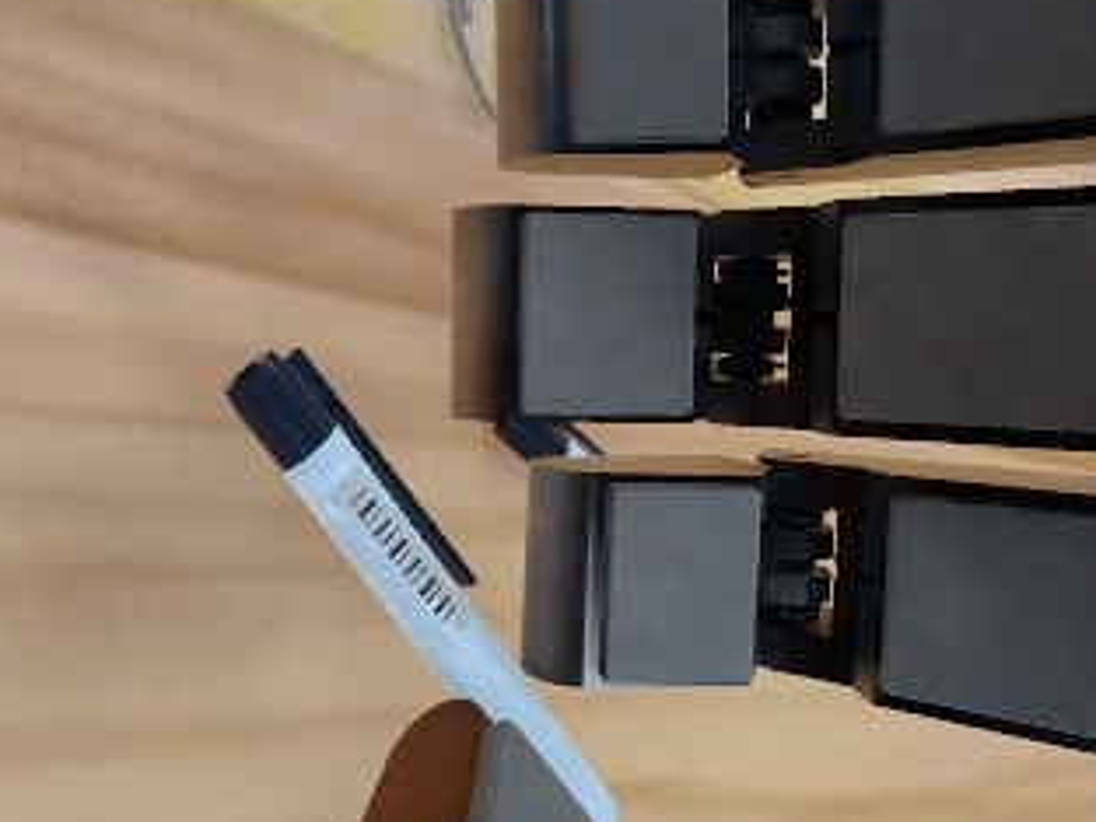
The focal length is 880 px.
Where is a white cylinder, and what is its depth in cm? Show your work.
Location: (327, 459)
Edges: (399, 624), (469, 570)
Apparent size = √((469 − 399)² + (624 − 570)²) = 88 px
Physical size ≈ 1.2 cm
Depth = focal length × physical size / apparent size = 880 × 1.2 / 88 = 12.0 cm
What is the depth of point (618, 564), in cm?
11.3
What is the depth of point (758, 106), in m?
0.124
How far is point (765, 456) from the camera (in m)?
0.131
